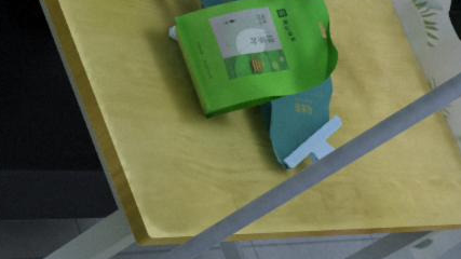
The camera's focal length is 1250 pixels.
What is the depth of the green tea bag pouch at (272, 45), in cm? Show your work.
Actual size ≈ 23.0 cm
Edges: (187, 68), (330, 30)
Size in pixels = √((330 − 187)² + (68 − 30)²) = 148 px
Depth = focal length × actual size / size in pixels = 1250 × 23.0 / 148 = 194.3 cm
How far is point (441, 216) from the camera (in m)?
2.320
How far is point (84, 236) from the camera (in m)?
1.720
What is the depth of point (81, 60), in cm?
167.8
